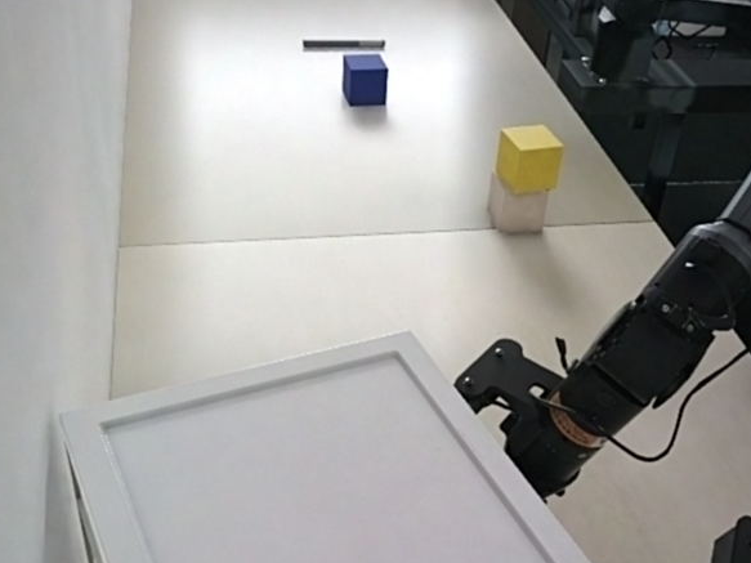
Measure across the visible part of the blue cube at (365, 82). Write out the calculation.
Actual span ≈ 8.1 cm
Endpoints: (365, 54), (365, 105)
Apparent span = 105 - 54 = 51 px
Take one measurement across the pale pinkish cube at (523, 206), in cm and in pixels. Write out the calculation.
Actual span ≈ 7.9 cm
Endpoints: (488, 200), (546, 210)
Apparent span = √((546 - 488)² + (210 - 200)²) = 59 px
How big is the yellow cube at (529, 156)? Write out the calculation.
Actual span ≈ 8.6 cm
Endpoints: (525, 191), (533, 126)
Apparent span = √((533 - 525)² + (191 - 126)²) = 65 px
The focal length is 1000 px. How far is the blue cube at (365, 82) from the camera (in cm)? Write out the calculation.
Depth = focal length × actual span / apparent span = 1000 × 8.1 / 51 = 158.8 cm
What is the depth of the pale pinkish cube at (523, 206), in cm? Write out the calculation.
Depth = focal length × actual span / apparent span = 1000 × 7.9 / 59 = 133.9 cm
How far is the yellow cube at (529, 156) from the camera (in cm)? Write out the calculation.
Depth = focal length × actual span / apparent span = 1000 × 8.6 / 65 = 132.3 cm
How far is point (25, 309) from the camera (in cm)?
56.3
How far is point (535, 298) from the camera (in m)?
1.185
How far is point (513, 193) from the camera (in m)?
1.261
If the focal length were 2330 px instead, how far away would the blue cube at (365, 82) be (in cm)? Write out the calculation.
Depth = focal length × actual span / apparent span = 2330 × 8.1 / 51 = 370.1 cm
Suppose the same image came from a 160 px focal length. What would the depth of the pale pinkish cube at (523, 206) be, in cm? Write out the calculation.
Depth = focal length × actual span / apparent span = 160 × 7.9 / 59 = 21.4 cm
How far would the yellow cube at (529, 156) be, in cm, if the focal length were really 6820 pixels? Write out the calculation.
Depth = focal length × actual span / apparent span = 6820 × 8.6 / 65 = 902.3 cm
